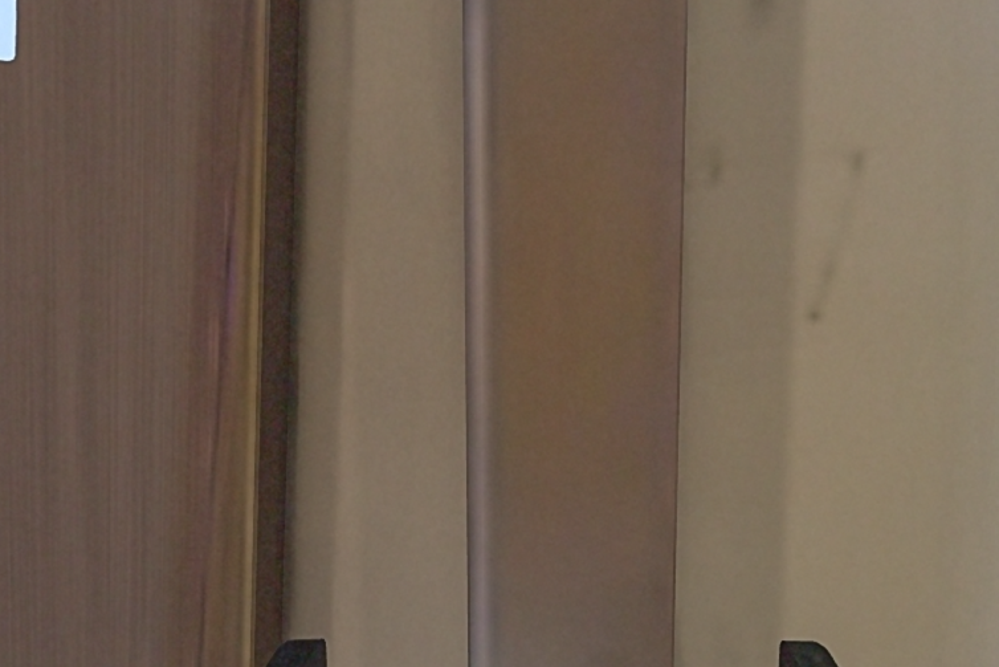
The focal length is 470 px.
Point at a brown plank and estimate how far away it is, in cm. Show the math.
Pixel: (545, 96)
Opposite edges: (465, 273), (682, 273)
Apparent span = 682 - 465 = 217 px
Actual span: about 5.1 cm
Depth = focal length * actual span / apparent span = 470 * 5.1 / 217 = 11.0 cm
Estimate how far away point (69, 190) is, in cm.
14.9
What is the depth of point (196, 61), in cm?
14.6
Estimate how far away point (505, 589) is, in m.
0.12
